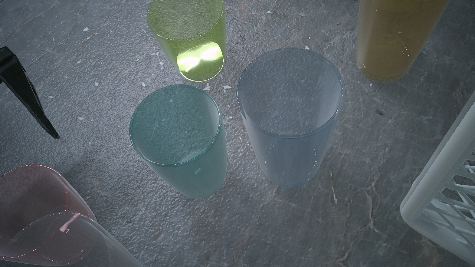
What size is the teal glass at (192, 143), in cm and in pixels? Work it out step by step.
Actual size ~ 11.1 cm
Endpoints: (146, 97), (225, 176)
Apparent size = sqrt((225 - 146)**2 + (176 - 97)**2) = 112 px
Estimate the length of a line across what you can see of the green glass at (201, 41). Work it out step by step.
Actual size ~ 7.8 cm
Endpoints: (157, 41), (226, 41)
Apparent size = 226 - 157 = 69 px
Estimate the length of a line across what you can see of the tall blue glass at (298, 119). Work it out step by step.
Actual size ~ 8.1 cm
Endpoints: (236, 97), (333, 132)
Apparent size = sqrt((333 - 236)**2 + (132 - 97)**2) = 103 px
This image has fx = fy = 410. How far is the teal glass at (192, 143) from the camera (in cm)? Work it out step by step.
Distance = focal length * actual size / apparent size = 410 * 11.1 / 112 = 40.6 cm
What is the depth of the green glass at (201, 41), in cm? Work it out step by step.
Distance = focal length * actual size / apparent size = 410 * 7.8 / 69 = 46.3 cm
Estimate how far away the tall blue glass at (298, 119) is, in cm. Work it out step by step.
Distance = focal length * actual size / apparent size = 410 * 8.1 / 103 = 32.2 cm
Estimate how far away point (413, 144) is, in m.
0.439
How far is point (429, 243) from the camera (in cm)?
39.1
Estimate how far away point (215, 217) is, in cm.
42.7
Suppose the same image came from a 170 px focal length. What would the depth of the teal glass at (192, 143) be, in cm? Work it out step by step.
Distance = focal length * actual size / apparent size = 170 * 11.1 / 112 = 16.8 cm
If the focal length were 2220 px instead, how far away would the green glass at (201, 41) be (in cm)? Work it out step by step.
Distance = focal length * actual size / apparent size = 2220 * 7.8 / 69 = 251.0 cm
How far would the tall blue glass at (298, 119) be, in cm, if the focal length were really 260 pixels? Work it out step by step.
Distance = focal length * actual size / apparent size = 260 * 8.1 / 103 = 20.4 cm
